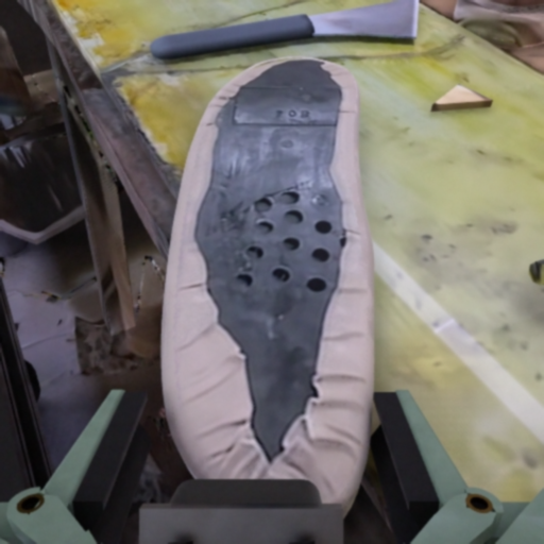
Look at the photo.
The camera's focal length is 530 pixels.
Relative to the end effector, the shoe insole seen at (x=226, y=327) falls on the left.
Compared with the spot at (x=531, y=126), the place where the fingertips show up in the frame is lower.
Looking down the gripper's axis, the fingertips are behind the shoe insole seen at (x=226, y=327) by 0.01 m.
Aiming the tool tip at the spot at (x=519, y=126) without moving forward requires 0.15 m right and 0.08 m up.
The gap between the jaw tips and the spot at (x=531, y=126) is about 0.24 m.
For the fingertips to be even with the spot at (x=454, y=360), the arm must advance 0.02 m.
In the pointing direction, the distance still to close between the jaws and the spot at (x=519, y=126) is 0.16 m.
